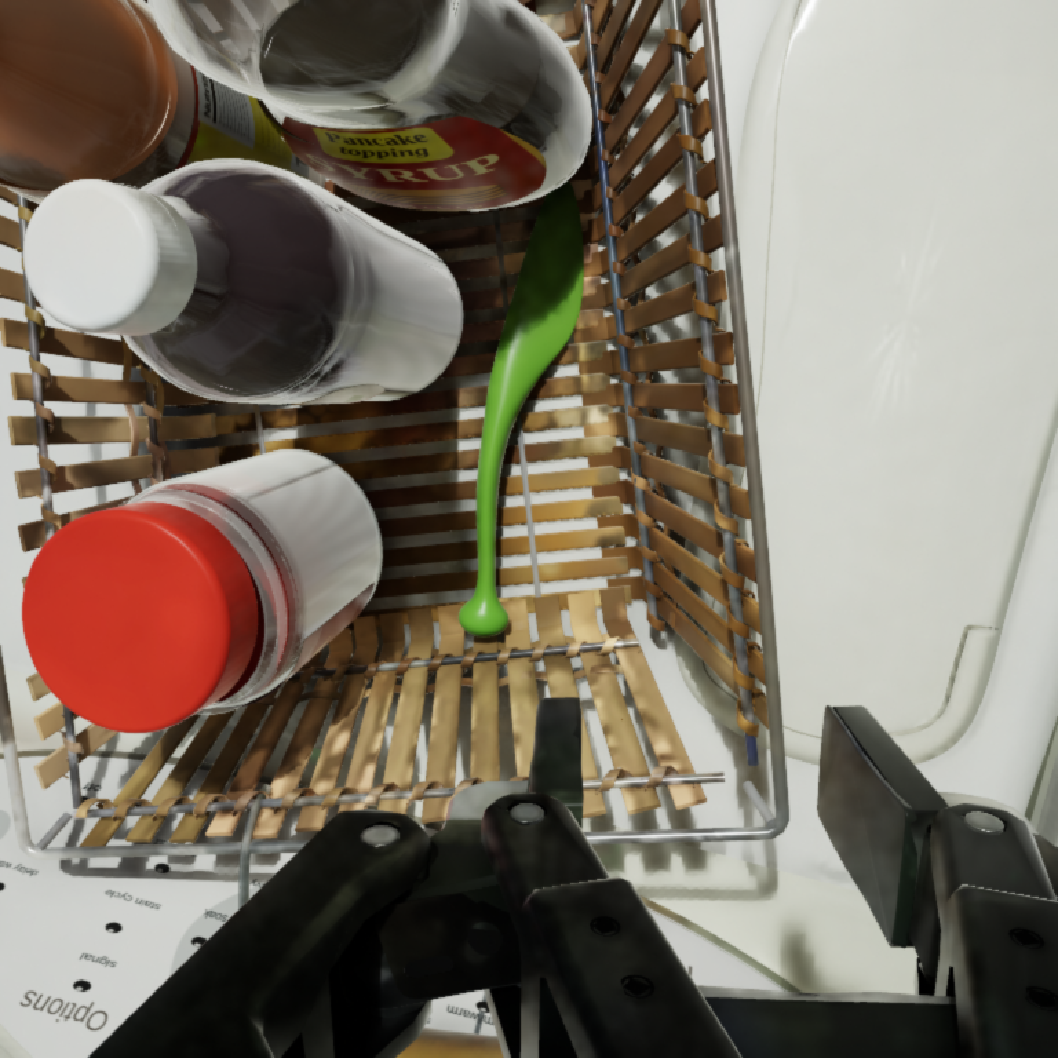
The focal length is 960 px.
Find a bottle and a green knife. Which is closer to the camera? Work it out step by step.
Bottle: at (183, 284), depth: about 20.1 cm
Green knife: at (537, 327), depth: about 35.6 cm
Depths: 20.1 < 35.6
Closer: bottle
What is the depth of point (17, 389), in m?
0.31
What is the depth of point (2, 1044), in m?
0.30
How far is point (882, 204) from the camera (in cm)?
33.3
